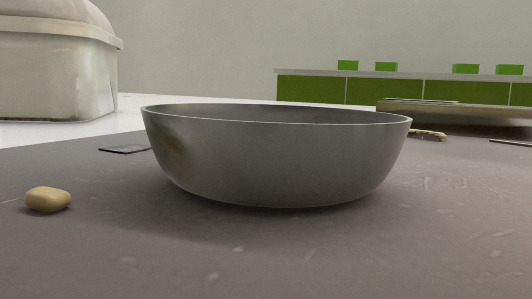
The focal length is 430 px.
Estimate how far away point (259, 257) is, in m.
0.092
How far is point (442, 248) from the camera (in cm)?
10.2
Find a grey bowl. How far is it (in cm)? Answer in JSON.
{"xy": [251, 148], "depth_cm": 11.2}
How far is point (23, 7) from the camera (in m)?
0.342
